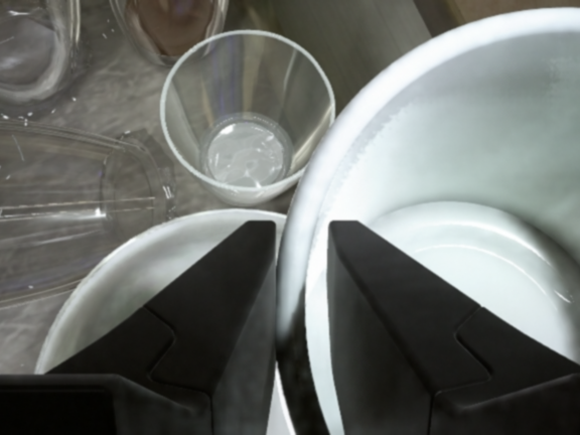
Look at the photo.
### Please tell me the depth of the small glass near x=268, y=127 as seen from the camera. (Unit: centimetres)
40.4 centimetres

### Would you say the spot at pixel x=145, y=97 is behind the spot at pixel x=394, y=356, depth-wise, from the camera's view?
Yes

### Checking: how far is the spot at pixel x=522, y=55 from my camera right now, in centimetres?
11.9 centimetres

### Which sits further from the lens, the spot at pixel x=505, y=285 or the spot at pixel x=379, y=334?
The spot at pixel x=505, y=285

### what is distance of the spot at pixel x=489, y=290 to the camera
(Unit: centimetres)
16.9 centimetres

